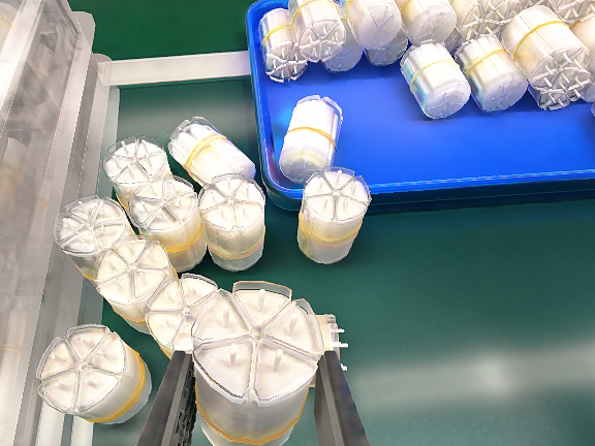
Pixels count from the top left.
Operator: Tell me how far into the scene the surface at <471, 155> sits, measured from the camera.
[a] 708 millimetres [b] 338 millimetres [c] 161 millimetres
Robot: b
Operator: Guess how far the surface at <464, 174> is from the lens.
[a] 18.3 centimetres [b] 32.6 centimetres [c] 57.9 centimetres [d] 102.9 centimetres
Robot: b
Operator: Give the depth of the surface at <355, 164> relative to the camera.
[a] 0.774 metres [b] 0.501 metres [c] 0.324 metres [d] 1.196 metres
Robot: c
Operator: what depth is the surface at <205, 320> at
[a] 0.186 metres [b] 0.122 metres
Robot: b
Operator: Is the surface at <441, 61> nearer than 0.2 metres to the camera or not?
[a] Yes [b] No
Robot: b
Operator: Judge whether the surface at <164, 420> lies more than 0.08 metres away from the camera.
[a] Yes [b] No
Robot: a
